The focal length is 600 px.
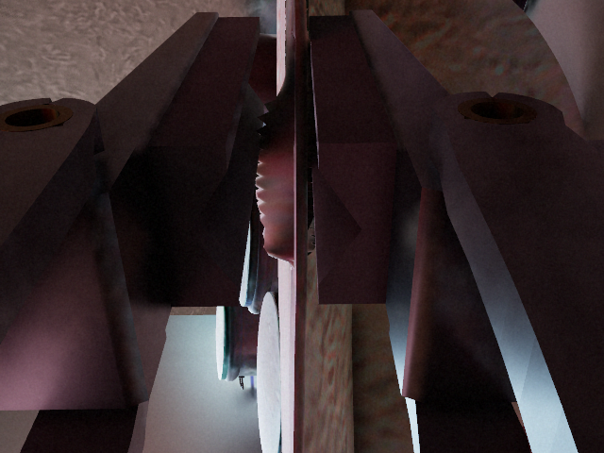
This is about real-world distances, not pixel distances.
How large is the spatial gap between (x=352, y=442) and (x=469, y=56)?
0.716 ft

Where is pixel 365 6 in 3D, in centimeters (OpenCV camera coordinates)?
(3.8, -13.0, 35.6)

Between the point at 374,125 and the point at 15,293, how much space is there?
0.130 feet

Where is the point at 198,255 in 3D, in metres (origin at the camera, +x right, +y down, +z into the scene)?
(-0.011, 0.003, 0.063)

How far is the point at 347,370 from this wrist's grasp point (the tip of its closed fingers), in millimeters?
225

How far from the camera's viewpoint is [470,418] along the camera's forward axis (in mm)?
55

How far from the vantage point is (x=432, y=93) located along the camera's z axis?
6.7 cm

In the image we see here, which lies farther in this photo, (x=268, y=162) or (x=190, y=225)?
(x=268, y=162)

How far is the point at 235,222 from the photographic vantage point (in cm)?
7.5

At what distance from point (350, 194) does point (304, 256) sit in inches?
1.37

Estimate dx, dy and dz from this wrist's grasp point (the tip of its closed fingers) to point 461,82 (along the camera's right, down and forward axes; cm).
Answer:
(9.1, -5.0, 21.9)

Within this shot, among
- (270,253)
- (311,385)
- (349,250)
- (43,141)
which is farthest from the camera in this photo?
(311,385)

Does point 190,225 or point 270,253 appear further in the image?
point 270,253

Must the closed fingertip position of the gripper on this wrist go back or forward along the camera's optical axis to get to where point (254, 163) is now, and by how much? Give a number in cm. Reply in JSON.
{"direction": "back", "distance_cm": 2.0}

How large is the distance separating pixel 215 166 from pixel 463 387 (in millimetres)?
31

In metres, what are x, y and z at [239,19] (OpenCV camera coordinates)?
(-0.011, -0.037, 0.108)

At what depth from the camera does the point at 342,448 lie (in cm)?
28.9

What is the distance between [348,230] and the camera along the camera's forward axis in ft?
0.21

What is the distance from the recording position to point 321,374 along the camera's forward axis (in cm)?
25.4

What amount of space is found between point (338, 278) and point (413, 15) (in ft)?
1.03

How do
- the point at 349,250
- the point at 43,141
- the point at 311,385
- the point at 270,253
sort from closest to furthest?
the point at 43,141 → the point at 349,250 → the point at 270,253 → the point at 311,385

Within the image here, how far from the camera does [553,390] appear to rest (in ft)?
0.07

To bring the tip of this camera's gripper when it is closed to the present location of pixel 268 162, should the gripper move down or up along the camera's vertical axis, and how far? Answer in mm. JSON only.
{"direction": "down", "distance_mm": 18}

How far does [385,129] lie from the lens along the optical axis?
6.0cm

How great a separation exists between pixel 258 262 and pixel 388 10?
1.24m

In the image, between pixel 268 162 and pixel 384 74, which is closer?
pixel 384 74

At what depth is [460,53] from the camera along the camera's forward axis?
33.4cm
